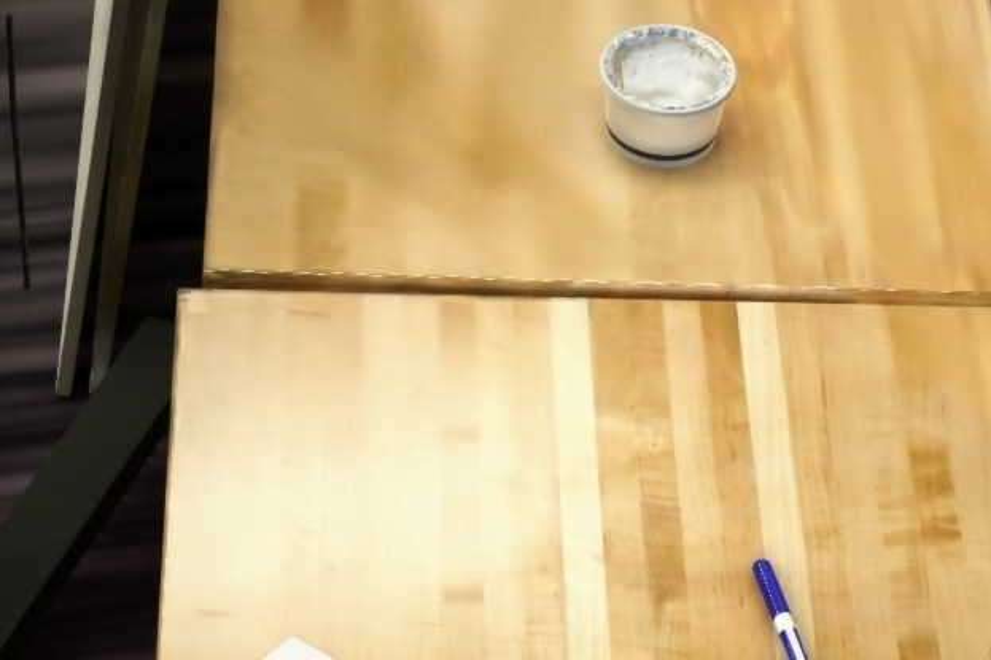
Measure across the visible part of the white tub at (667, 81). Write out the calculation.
Real size ≈ 10.7 cm
Edges: (668, 23), (668, 166)
Size in the image = 166 - 23 = 143 px
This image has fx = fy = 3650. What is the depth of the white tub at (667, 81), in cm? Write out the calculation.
Distance = focal length × real size / size in the image = 3650 × 10.7 / 143 = 273.1 cm
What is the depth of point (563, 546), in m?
2.352
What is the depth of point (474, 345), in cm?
248.2
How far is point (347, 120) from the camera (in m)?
2.643
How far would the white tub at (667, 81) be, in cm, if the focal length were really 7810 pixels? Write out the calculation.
Distance = focal length × real size / size in the image = 7810 × 10.7 / 143 = 584.4 cm
